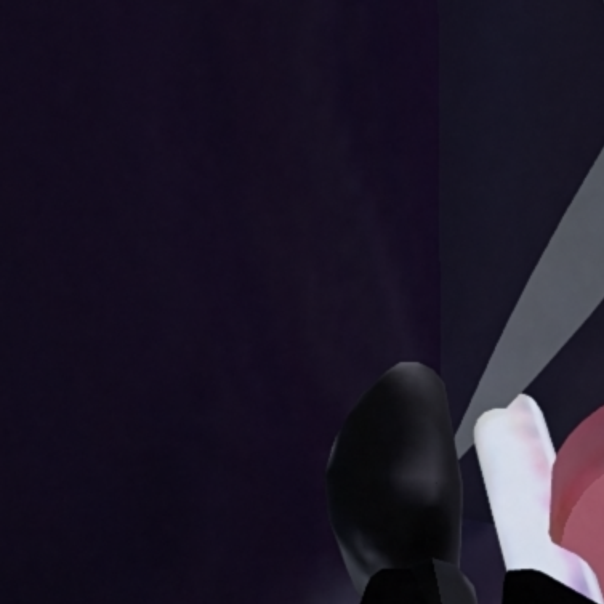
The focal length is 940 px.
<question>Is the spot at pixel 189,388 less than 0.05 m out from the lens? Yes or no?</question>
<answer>No.</answer>
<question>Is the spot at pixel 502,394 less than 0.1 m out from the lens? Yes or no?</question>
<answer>No.</answer>
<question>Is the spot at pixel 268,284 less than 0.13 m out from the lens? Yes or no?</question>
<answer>Yes.</answer>
